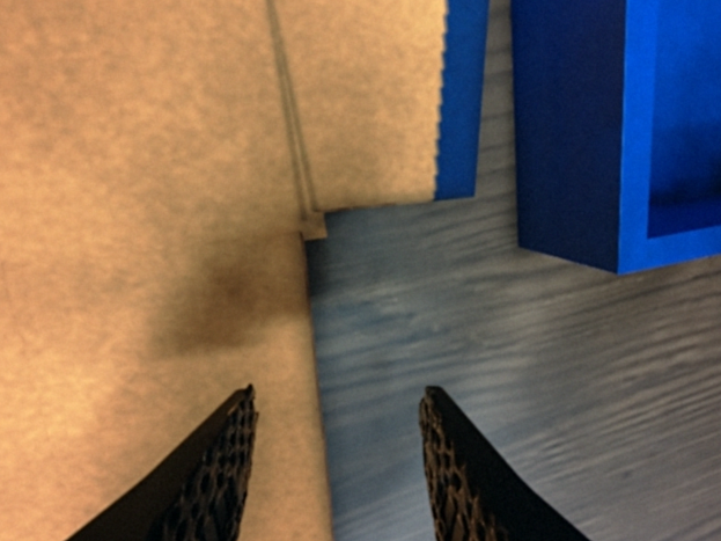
Find the real distance, not the image one, between the surface at column 286, row 455 and the surface at column 660, row 335.
a. 0.088 metres b. 0.048 metres c. 0.158 metres d. 0.027 metres

c

What's the range from the camera to the surface at column 661, row 79?
a. 0.071 metres b. 0.042 metres c. 0.121 metres

c

distance camera the surface at column 660, row 335
a. 0.340 metres b. 0.155 metres

b

What's the camera-distance offset of the surface at column 286, row 455 beyond the surface at column 596, row 77?
a. 0.300 metres b. 0.038 metres c. 0.151 metres d. 0.076 metres

b

In three-dimensional space, how far apart are the surface at column 661, row 79 and the surface at column 596, row 77?
a. 0.031 metres b. 0.060 metres

b

